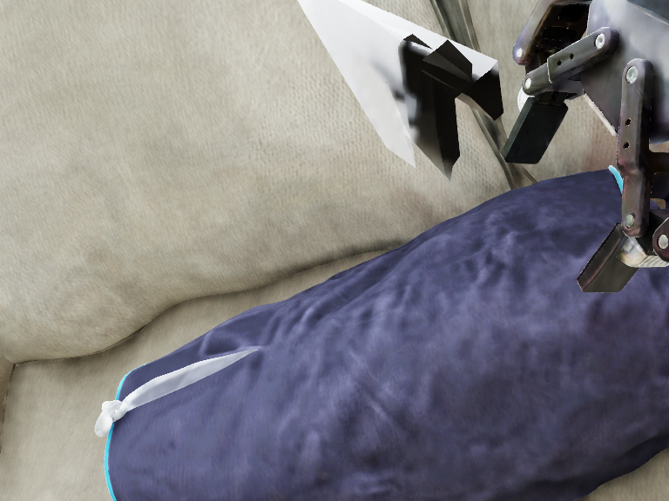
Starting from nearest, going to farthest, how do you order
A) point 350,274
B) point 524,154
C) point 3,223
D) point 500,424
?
1. point 524,154
2. point 500,424
3. point 350,274
4. point 3,223

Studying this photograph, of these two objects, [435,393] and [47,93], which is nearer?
[435,393]

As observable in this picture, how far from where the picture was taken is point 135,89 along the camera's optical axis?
51.0cm

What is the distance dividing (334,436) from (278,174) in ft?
0.70

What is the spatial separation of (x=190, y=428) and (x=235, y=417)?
0.102 feet

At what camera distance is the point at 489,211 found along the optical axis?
0.45 meters

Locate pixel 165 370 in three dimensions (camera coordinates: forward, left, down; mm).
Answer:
(469, 118, 84)

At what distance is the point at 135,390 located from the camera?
0.47 m

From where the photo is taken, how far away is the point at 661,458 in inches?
16.63

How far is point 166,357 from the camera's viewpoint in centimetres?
49.1

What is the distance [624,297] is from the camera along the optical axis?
14.67 inches

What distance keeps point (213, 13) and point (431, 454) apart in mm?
330

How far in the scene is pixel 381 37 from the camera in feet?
0.06

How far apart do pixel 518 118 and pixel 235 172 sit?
25.1cm

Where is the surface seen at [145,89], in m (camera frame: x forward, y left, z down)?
(0.508, 0.143, -0.122)

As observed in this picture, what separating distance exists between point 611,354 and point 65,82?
1.420 feet

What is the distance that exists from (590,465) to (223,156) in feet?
1.10

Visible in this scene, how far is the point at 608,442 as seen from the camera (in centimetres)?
39.1

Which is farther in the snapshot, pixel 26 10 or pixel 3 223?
pixel 3 223

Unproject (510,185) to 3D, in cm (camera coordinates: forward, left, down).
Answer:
(54.1, -14.1, -5.2)

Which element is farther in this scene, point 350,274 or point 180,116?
point 180,116

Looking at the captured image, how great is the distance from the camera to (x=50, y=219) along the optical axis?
57.5cm

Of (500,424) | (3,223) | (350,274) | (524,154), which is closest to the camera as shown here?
(524,154)
